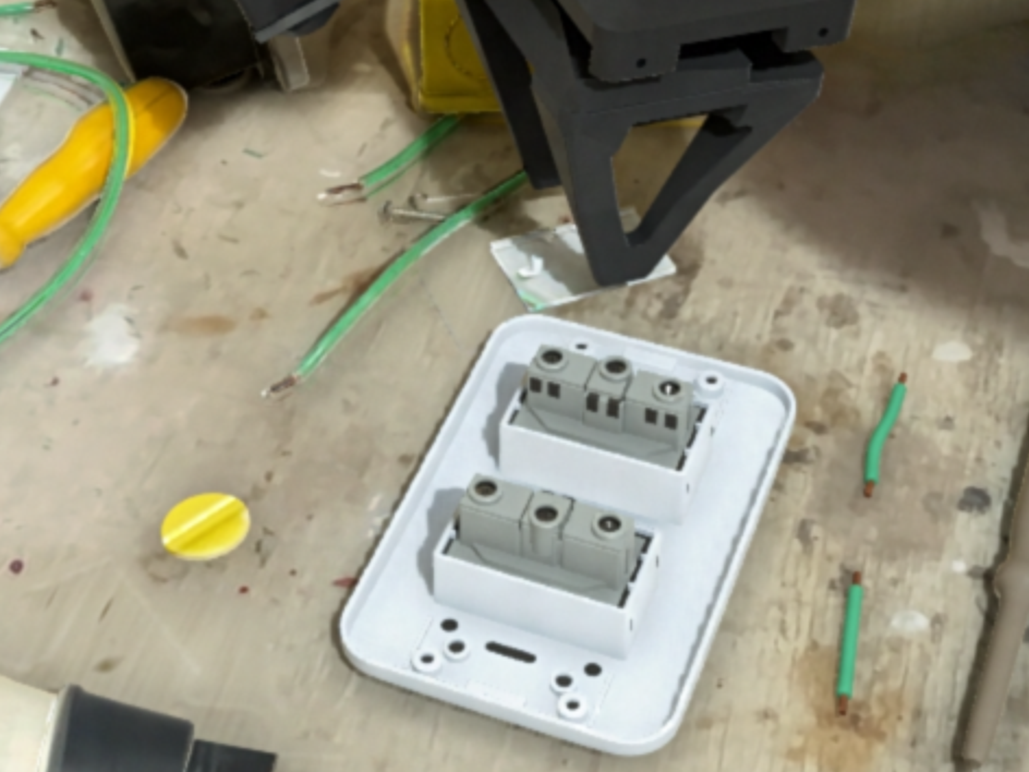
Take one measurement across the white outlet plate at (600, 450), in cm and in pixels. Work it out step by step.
Physical size: about 7.9 cm
Edge pixels: (421, 468), (732, 586)
Size in pixels = sqrt((732 - 421)^2 + (586 - 468)^2) = 333 px
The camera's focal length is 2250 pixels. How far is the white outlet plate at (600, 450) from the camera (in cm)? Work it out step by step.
Distance from the camera = focal length * physical size / size in pixels = 2250 * 7.9 / 333 = 53.4 cm
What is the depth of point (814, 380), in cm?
56.8
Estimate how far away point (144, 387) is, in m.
0.577
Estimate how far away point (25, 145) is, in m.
0.655
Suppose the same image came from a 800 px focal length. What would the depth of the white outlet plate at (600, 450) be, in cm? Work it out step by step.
Distance from the camera = focal length * physical size / size in pixels = 800 * 7.9 / 333 = 19.0 cm
